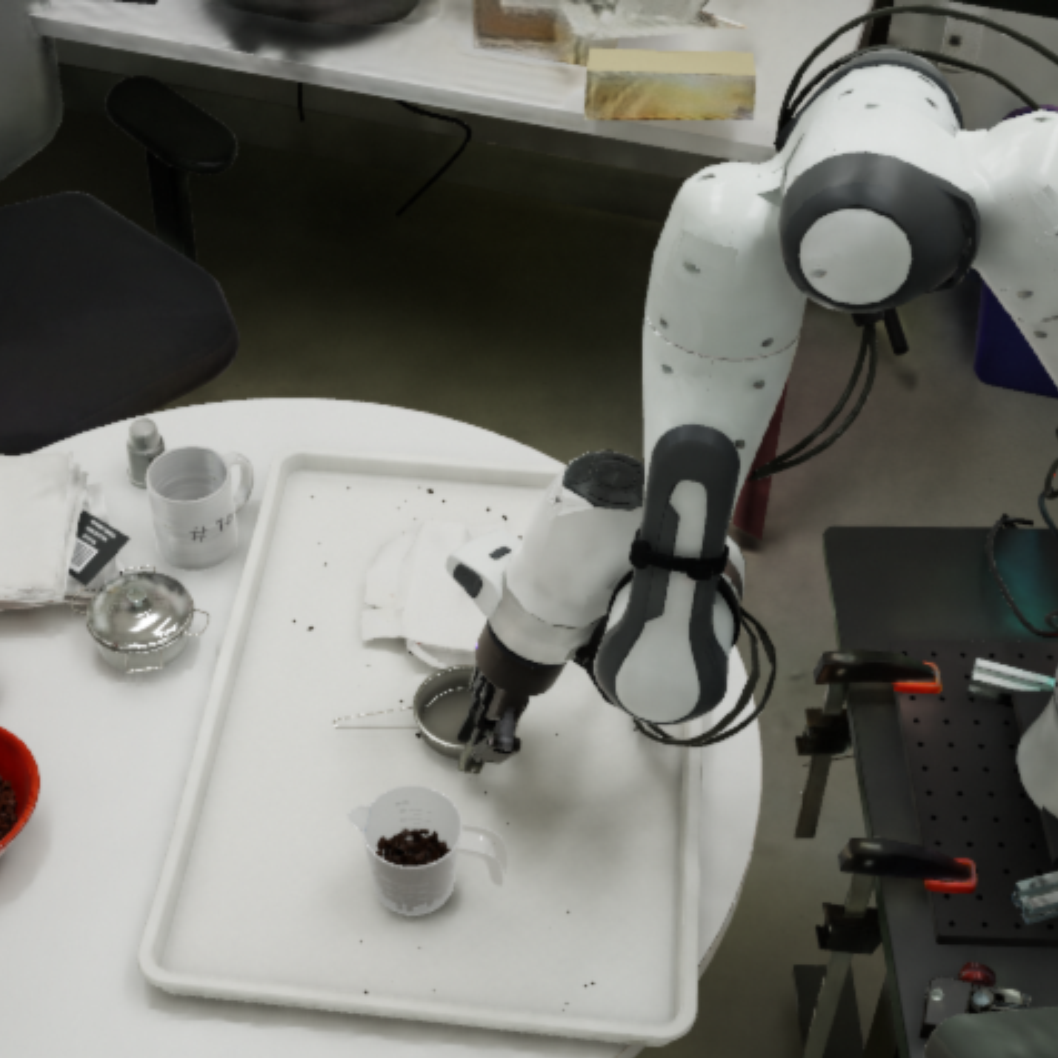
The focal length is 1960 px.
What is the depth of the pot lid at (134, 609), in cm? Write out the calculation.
Physical size ≈ 9.6 cm
Edge pixels: (89, 619), (190, 599)
Size in pixels = √((190 − 89)² + (619 − 599)²) = 103 px
Depth = focal length × physical size ÷ size in pixels = 1960 × 9.6 ÷ 103 = 182.7 cm
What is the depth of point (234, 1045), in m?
1.557
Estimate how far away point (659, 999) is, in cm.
157.5
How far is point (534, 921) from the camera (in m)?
1.629
